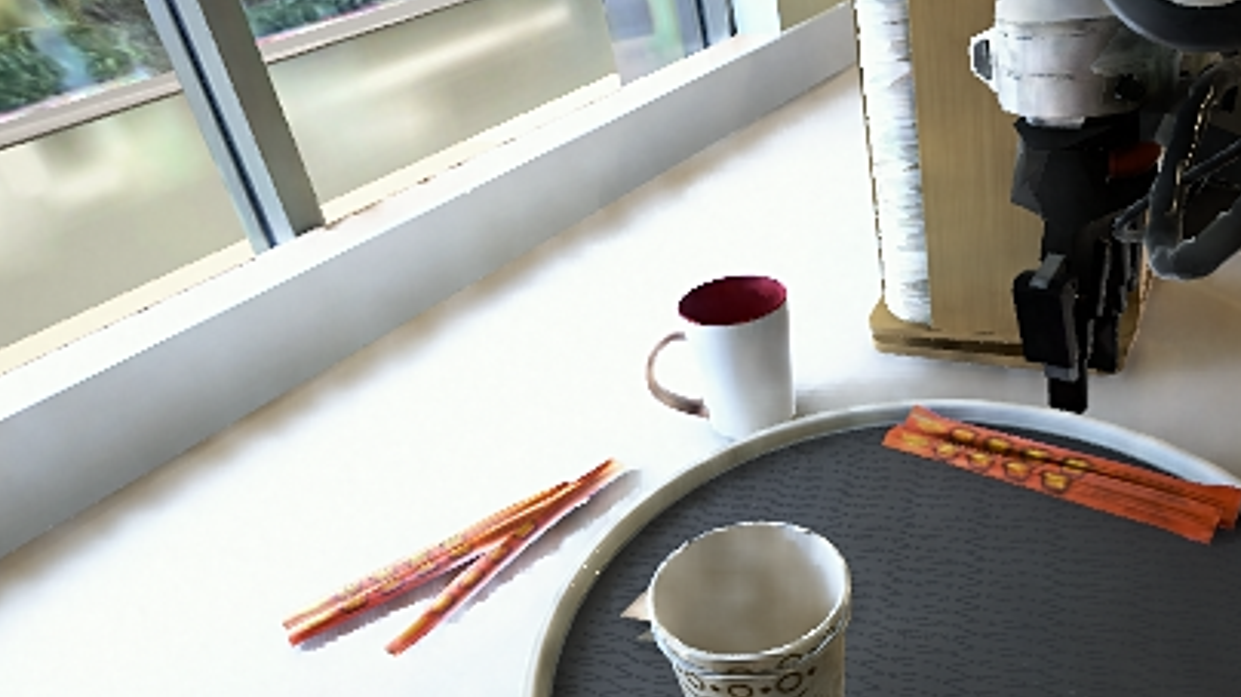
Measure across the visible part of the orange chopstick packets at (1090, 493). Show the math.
Physical size ≈ 21.9 cm
Edge pixels: (885, 438), (1215, 527)
Size in pixels = √((1215 - 885)² + (527 - 438)²) = 342 px
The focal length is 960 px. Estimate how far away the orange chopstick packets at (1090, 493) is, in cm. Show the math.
Depth = focal length · physical size / size in pixels = 960 · 21.9 / 342 = 61.5 cm
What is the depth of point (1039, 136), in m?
0.49
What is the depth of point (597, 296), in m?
1.07
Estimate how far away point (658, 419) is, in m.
0.83
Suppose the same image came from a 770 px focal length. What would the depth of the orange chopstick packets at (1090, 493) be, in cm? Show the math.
Depth = focal length · physical size / size in pixels = 770 · 21.9 / 342 = 49.3 cm
